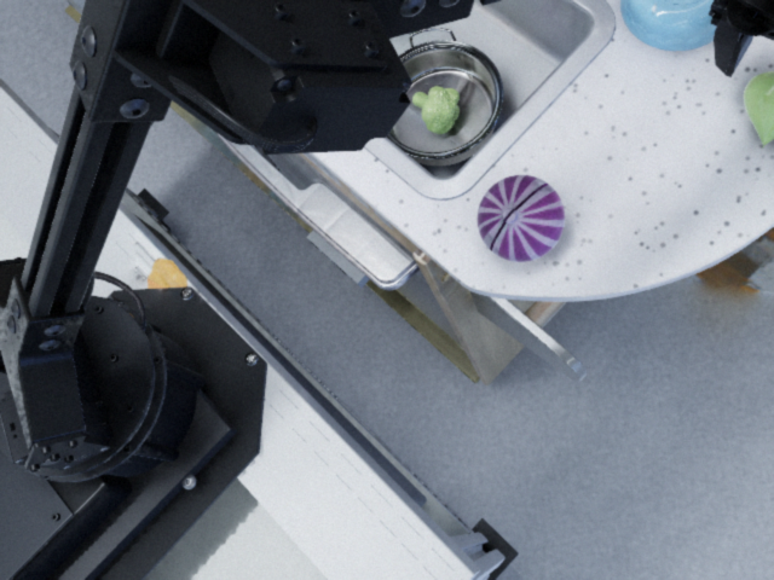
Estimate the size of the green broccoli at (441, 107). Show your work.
True span: about 3.4 cm
Edge pixels: (430, 88), (452, 127)
Span in pixels = sqrt((452 - 430)^2 + (127 - 88)^2) = 45 px
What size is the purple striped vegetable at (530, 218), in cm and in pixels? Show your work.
True span: about 5.5 cm
Edge pixels: (476, 218), (564, 218)
Span in pixels = 564 - 476 = 88 px
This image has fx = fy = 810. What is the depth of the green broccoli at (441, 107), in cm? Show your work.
Depth = focal length * true span / span in pixels = 810 * 3.4 / 45 = 61.2 cm
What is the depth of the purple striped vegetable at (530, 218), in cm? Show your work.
Depth = focal length * true span / span in pixels = 810 * 5.5 / 88 = 50.6 cm
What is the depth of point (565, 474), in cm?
102.3
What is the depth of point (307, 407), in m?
0.499
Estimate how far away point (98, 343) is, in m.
0.445
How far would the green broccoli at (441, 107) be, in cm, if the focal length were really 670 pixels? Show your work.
Depth = focal length * true span / span in pixels = 670 * 3.4 / 45 = 50.6 cm
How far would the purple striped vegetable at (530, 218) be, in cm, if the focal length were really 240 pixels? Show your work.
Depth = focal length * true span / span in pixels = 240 * 5.5 / 88 = 15.0 cm
